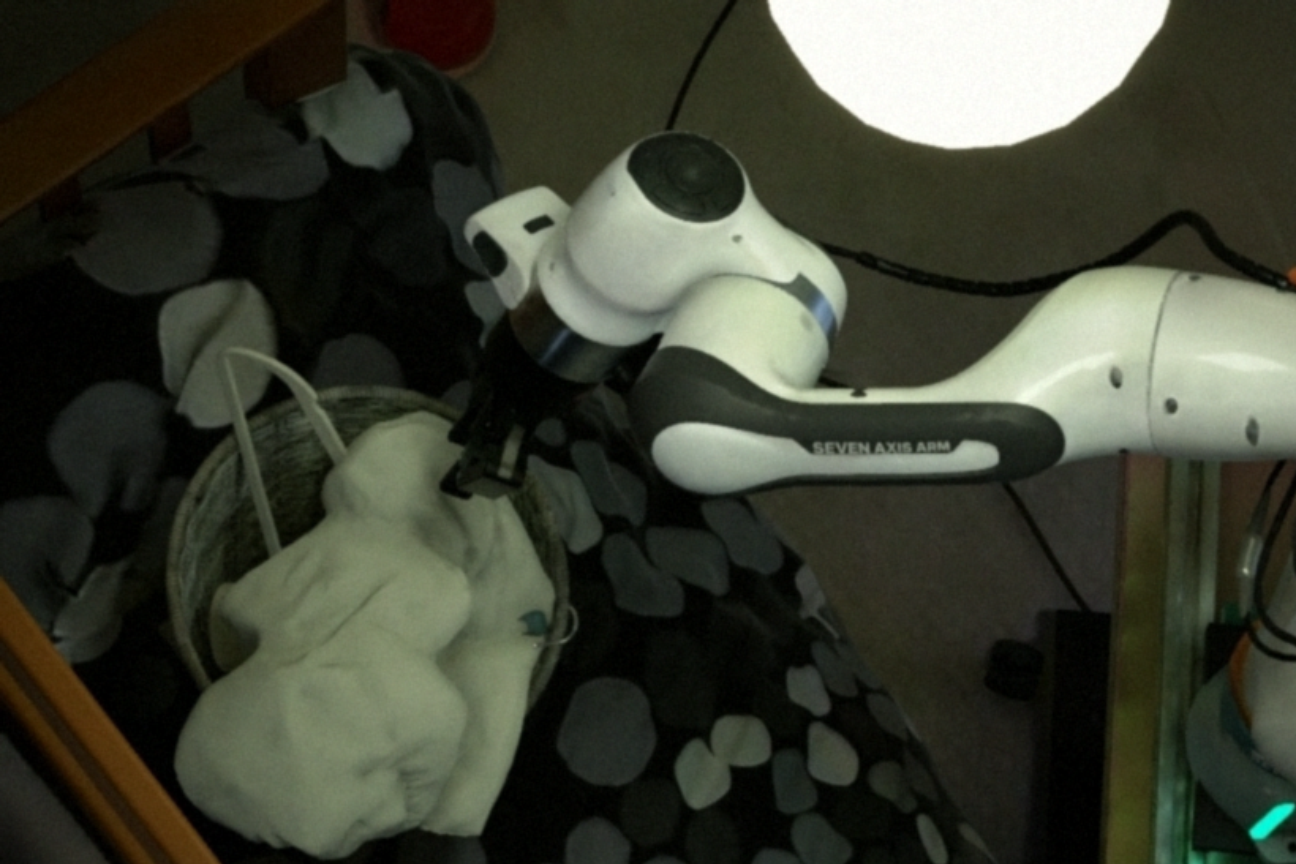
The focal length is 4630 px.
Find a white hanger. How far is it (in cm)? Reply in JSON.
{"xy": [304, 394], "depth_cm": 307.9}
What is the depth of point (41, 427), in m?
3.377
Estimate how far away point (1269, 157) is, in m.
4.456
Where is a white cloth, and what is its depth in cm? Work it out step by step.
Pixel: (443, 659)
Opposite edges: (313, 856), (445, 420)
Size in pixels = sqrt((445 - 313)^2 + (856 - 420)^2) = 456 px
True size ≈ 30.8 cm
Depth = focal length * true size / size in pixels = 4630 * 30.8 / 456 = 312.7 cm
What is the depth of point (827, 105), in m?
4.433
